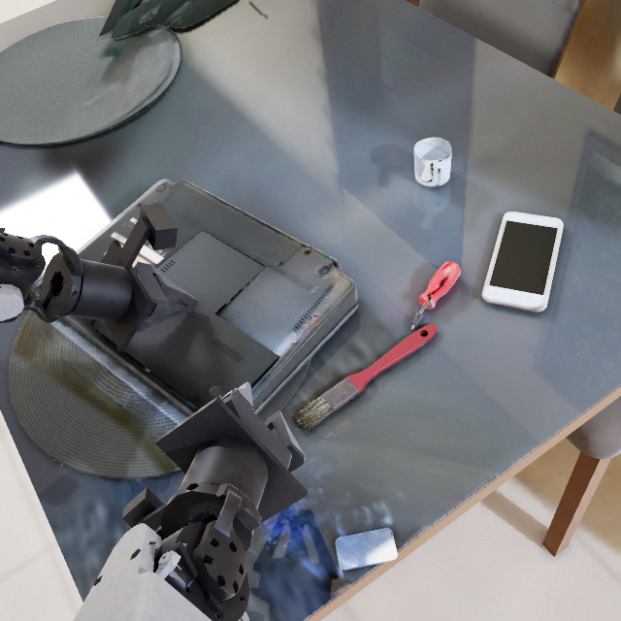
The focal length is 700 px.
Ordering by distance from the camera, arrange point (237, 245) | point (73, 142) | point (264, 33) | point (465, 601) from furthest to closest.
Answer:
1. point (465, 601)
2. point (264, 33)
3. point (73, 142)
4. point (237, 245)

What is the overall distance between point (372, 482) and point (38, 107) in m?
0.870

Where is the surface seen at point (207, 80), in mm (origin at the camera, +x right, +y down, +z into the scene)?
(-171, -382, 1160)

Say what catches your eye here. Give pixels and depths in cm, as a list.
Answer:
- red screwdriver [426,301]: 79.6 cm
- grey round placemat [86,83]: 119.4 cm
- small rectangular plate [376,553]: 63.8 cm
- white measuring scoop [435,156]: 94.7 cm
- red handled brush [413,343]: 77.3 cm
- white smartphone [514,260]: 82.4 cm

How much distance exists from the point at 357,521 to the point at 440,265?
334 mm

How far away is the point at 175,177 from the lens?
1.015 m

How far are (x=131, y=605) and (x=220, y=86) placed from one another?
954 millimetres

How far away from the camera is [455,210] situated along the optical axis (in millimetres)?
902

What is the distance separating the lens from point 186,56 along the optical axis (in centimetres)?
121.3

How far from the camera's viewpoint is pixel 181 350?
30.07 inches

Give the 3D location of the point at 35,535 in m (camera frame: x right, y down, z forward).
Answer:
(-0.600, 0.490, 1.528)

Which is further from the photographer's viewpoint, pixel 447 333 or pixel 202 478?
pixel 447 333

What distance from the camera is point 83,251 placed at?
2.914 ft

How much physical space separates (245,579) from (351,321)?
1.384 feet

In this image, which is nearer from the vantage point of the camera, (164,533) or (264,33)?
(164,533)

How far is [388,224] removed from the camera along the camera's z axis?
2.955ft

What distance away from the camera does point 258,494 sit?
0.494m

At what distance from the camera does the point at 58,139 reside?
1100mm
